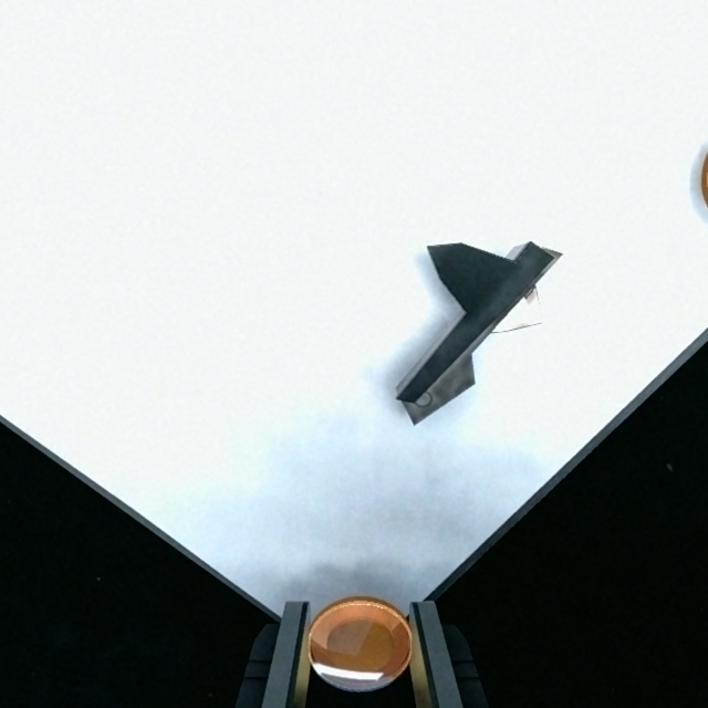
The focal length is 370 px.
proximity winner the surface at x=60, y=556 vs the surface at x=490, y=147: The surface at x=490, y=147.
range the surface at x=356, y=425 to the surface at x=50, y=139: 4.6 in.
estimated depth of the surface at x=50, y=139: 4.0 in.
depth at the surface at x=356, y=425: 4.6 in.
